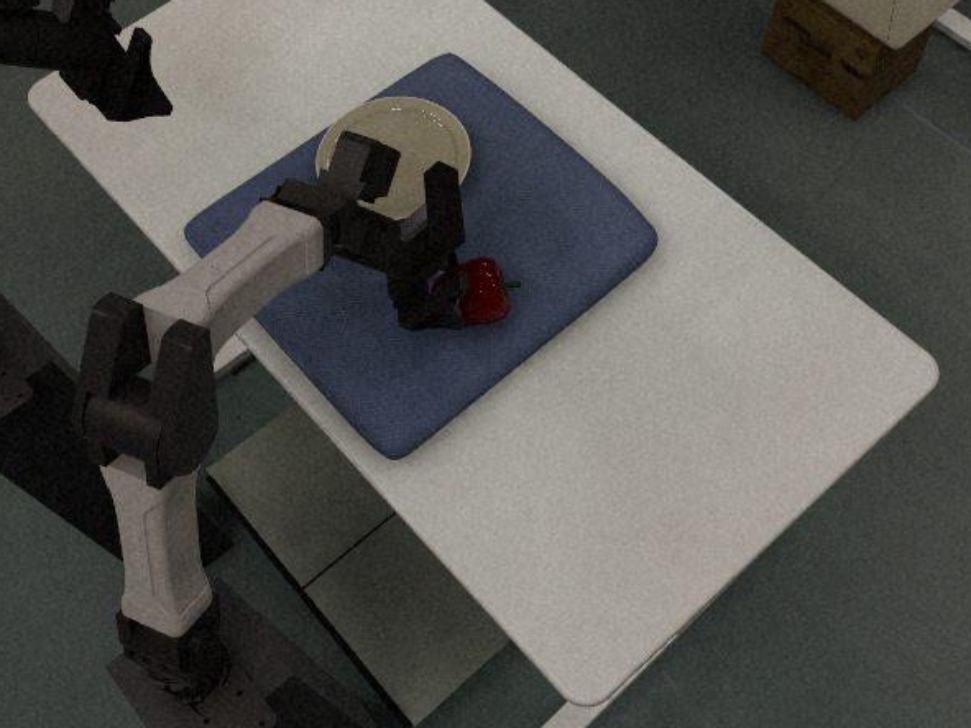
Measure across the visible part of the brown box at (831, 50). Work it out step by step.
Real size ≈ 35.0 cm
Edge pixels: (767, 30), (911, 75)
Size in the image = sqrt((911 - 767)^2 + (75 - 30)^2) = 151 px
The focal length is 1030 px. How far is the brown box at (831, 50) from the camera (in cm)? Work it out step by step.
Distance from the camera = focal length * real size / size in the image = 1030 * 35.0 / 151 = 238.7 cm
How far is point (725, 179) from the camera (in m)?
2.249
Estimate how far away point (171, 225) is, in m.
1.323
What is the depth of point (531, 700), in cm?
174.4
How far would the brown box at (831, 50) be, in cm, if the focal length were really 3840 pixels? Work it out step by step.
Distance from the camera = focal length * real size / size in the image = 3840 * 35.0 / 151 = 890.1 cm
